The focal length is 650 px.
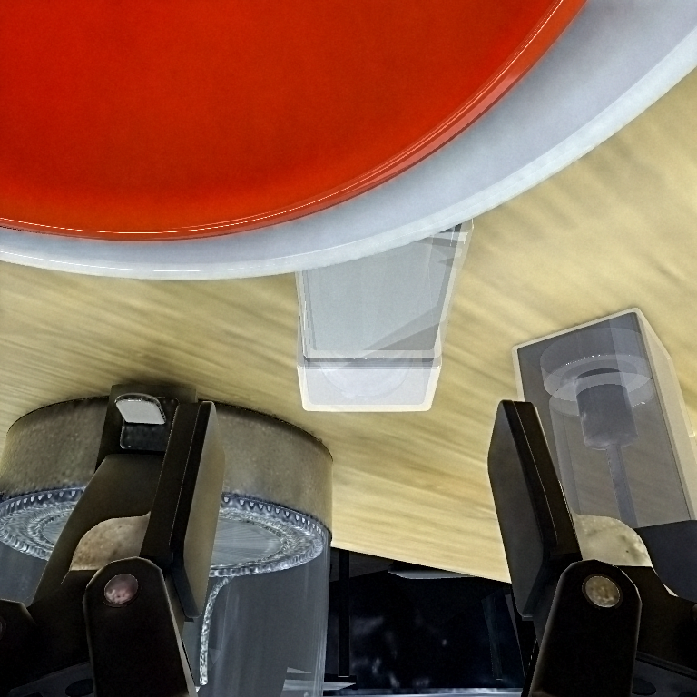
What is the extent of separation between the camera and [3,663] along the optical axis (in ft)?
0.30

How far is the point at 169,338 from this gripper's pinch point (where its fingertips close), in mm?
106

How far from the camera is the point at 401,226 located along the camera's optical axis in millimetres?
102

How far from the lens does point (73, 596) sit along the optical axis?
0.340 feet

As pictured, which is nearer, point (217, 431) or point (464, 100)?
point (464, 100)

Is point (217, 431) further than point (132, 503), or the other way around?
point (132, 503)

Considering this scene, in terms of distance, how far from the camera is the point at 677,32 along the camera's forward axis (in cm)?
7.5

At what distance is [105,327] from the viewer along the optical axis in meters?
0.22

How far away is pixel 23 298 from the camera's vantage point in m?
0.20

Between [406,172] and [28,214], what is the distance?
0.06 m

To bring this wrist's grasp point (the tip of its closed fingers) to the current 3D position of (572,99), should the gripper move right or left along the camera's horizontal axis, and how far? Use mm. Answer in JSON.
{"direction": "right", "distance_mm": 27}

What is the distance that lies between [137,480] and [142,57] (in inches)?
6.04

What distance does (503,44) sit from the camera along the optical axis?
69 mm

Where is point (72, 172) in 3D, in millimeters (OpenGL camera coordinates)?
(-39, 25, -93)

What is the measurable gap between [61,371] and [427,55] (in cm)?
21.2

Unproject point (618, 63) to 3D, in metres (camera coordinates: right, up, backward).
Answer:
(0.033, 0.035, -0.080)

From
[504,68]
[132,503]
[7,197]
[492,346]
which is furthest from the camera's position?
[492,346]

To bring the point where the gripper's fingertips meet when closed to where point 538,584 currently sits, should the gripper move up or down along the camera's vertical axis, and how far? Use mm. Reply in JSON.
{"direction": "down", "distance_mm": 26}

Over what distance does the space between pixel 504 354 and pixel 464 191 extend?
148mm

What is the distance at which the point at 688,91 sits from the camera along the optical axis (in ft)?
0.45

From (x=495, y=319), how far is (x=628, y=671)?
0.14 metres

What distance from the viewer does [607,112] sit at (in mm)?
83

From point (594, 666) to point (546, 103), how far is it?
0.08 meters

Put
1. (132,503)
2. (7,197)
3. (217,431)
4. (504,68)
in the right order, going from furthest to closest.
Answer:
(132,503) → (217,431) → (7,197) → (504,68)

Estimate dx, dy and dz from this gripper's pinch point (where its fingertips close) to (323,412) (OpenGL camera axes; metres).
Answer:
(-0.013, -0.013, -0.137)

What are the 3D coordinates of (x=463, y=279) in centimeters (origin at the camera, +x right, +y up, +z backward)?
(3.5, 2.1, -19.7)

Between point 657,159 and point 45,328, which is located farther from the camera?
point 45,328
